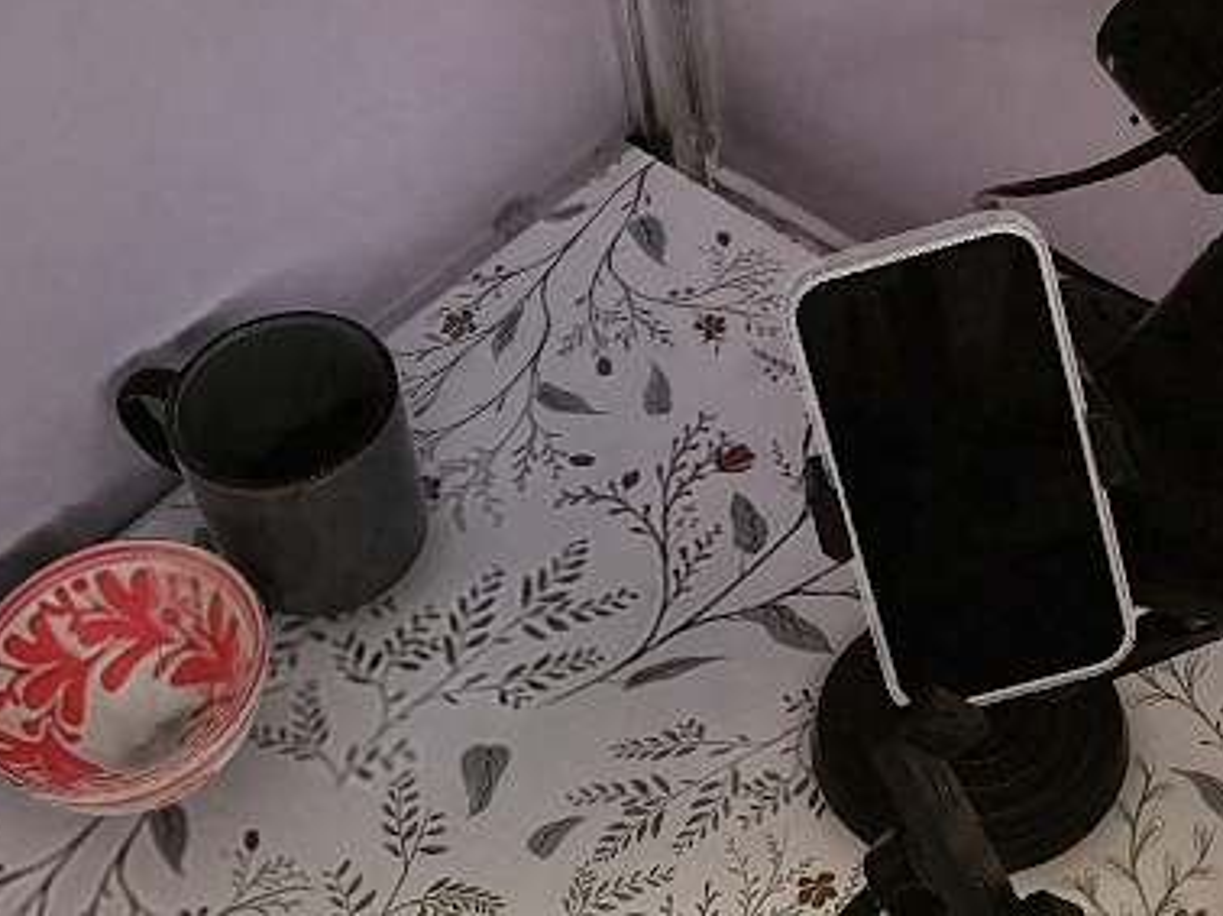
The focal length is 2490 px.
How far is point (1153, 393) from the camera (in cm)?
76.7
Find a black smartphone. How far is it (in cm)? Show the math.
Position in the image: (975, 535)
Opposite edges: (838, 496), (1086, 430)
Span in the image = √((1086 - 838)² + (496 - 430)²) = 257 px
Actual span ≈ 7.3 cm
Distance = focal length × actual span / span in the image = 2490 × 7.3 / 257 = 70.7 cm
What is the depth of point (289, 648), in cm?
97.8
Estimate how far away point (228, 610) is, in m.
0.932
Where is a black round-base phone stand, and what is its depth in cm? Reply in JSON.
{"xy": [930, 801], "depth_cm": 63.5}
